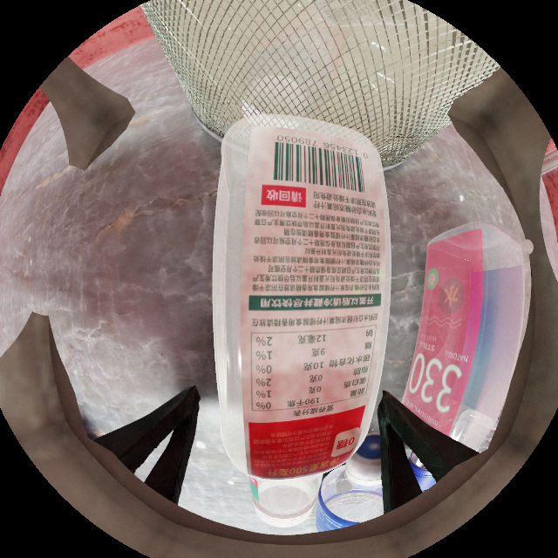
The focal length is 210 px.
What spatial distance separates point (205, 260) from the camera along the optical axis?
4.51 inches

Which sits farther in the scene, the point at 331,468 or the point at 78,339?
the point at 78,339

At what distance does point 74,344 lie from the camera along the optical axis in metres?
0.104

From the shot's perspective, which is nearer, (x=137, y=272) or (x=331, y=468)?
(x=331, y=468)

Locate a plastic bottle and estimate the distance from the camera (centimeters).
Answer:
(304, 234), 4.9 centimeters

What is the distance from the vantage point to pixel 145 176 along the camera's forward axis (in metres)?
0.116

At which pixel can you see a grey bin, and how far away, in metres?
(417, 139), 0.082 metres

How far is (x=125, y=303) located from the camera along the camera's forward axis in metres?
0.110

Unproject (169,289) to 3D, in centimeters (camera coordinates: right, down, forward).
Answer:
(-6.4, 0.6, 11.2)

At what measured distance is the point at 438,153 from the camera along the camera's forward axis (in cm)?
13.3

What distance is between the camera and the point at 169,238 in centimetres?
11.4

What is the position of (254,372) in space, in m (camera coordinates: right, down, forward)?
(-0.006, 0.023, 0.048)

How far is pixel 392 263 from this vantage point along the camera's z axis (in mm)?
120

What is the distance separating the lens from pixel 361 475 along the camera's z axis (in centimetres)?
6.9

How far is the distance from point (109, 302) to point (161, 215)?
0.225 ft

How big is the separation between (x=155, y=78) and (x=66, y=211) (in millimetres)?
165

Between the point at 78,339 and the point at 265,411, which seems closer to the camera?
the point at 265,411

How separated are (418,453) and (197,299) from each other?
0.127m
